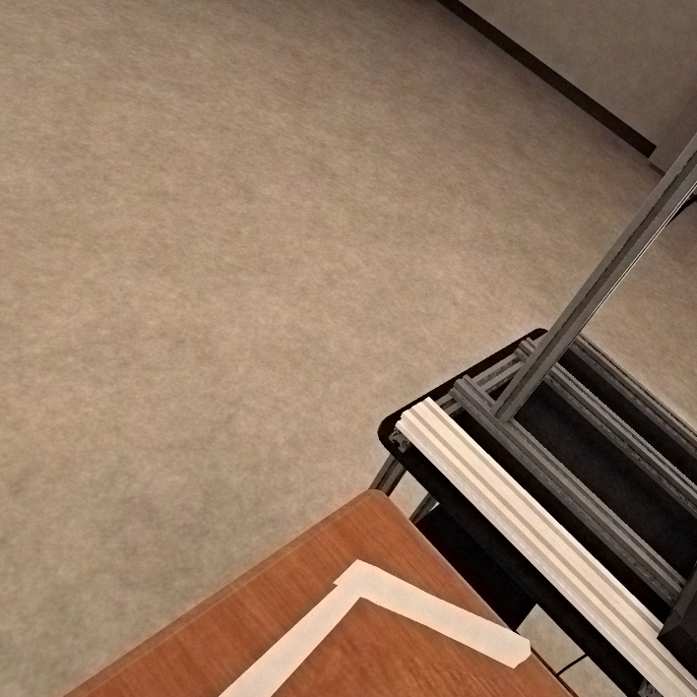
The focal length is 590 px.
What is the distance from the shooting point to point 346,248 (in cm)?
191.3

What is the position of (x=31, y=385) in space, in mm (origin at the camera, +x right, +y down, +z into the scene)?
(-580, 75, 1205)

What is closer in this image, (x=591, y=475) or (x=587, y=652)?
(x=587, y=652)

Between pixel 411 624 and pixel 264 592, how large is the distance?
9.7 cm

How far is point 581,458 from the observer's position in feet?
1.93

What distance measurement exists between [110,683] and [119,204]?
1559mm

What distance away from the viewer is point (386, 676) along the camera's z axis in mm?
339

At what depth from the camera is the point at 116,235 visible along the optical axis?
5.228 feet

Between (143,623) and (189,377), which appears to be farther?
(189,377)

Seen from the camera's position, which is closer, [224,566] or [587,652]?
[587,652]

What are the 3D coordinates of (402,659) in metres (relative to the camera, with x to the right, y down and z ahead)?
(0.034, 0.193, 0.350)

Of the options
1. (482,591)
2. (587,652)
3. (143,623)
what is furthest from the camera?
(143,623)

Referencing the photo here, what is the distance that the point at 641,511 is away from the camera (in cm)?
55.9

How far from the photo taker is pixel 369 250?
195.4cm

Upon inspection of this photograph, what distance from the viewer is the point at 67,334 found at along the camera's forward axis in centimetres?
131.9

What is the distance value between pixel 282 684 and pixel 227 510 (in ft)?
2.75

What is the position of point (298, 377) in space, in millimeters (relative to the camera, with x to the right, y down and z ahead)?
(-110, 74, 1437)

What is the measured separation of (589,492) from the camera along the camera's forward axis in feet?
1.64

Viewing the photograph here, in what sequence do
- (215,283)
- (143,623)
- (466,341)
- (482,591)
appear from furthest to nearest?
(466,341)
(215,283)
(143,623)
(482,591)

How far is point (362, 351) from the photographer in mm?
1580

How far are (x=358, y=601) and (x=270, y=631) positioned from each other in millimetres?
59

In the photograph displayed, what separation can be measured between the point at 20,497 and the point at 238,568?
36.8cm

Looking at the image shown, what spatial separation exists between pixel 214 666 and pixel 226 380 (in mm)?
1062
